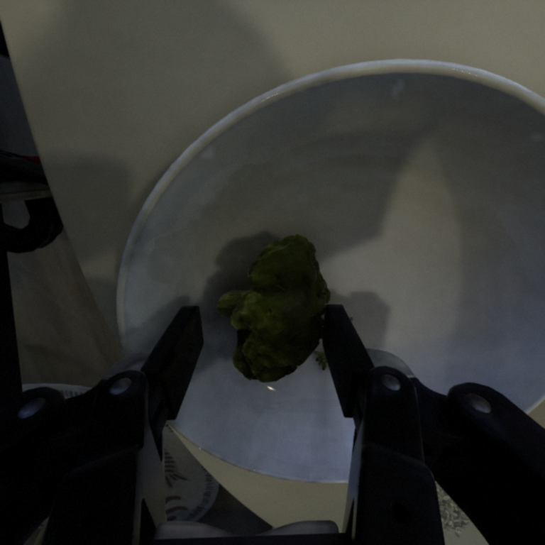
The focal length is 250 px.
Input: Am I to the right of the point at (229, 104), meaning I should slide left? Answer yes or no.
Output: yes
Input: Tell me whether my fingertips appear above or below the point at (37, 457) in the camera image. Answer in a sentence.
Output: The fingertips appear above the point at (37, 457) in the camera image.
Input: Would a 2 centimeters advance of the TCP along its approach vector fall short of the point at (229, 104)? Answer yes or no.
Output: yes
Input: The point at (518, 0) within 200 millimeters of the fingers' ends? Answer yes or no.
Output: yes
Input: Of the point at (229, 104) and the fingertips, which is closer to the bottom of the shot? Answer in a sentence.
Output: The fingertips are nearer the bottom of the shot than the point at (229, 104).
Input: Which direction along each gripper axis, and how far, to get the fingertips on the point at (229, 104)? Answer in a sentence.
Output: The TCP reaches the point at (229, 104) after a tool-frame translation of 0.015 meters to the left, 0.089 meters up and 0.036 meters forward.
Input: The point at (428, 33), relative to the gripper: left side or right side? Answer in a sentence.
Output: To reach the point at (428, 33), the hand has to go right.
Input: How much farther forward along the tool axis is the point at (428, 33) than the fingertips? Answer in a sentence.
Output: The point at (428, 33) lies ahead of the gripper tips, along the gripper axis, by 0.036 meters.
